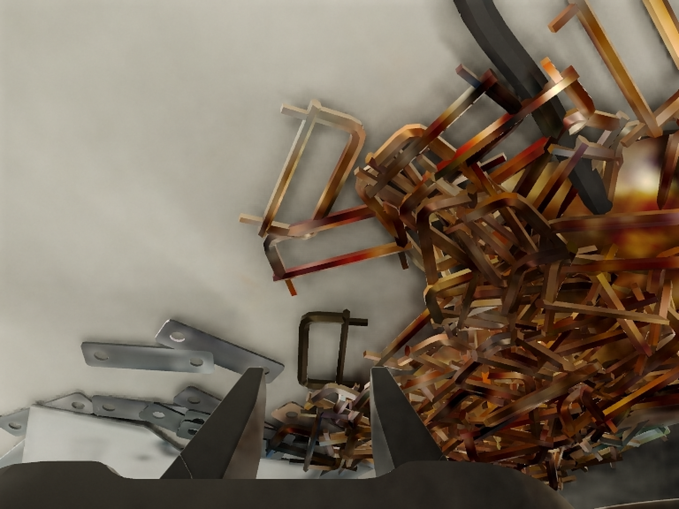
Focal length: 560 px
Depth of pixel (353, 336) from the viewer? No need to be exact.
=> 16 cm
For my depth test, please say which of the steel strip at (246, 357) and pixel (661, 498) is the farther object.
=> pixel (661, 498)
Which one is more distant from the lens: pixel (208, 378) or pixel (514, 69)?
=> pixel (208, 378)
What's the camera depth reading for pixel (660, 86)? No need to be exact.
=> 11 cm
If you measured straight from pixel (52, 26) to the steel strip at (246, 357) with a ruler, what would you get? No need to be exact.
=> 10 cm
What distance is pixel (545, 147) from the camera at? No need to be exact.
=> 11 cm
